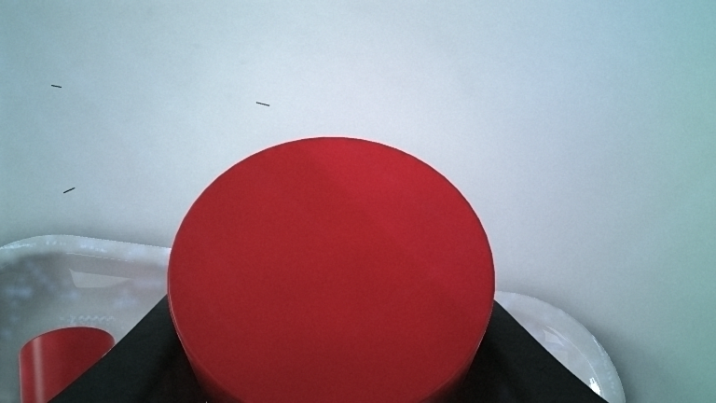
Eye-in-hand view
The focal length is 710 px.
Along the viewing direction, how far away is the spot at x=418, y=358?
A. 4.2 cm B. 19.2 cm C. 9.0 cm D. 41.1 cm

C

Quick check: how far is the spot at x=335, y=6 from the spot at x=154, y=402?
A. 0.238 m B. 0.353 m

A

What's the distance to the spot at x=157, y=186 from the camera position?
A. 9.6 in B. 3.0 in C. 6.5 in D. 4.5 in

A

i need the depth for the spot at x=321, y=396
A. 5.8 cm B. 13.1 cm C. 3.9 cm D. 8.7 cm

D

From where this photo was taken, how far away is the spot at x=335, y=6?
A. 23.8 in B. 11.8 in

B

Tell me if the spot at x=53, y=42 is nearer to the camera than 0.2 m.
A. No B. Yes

A

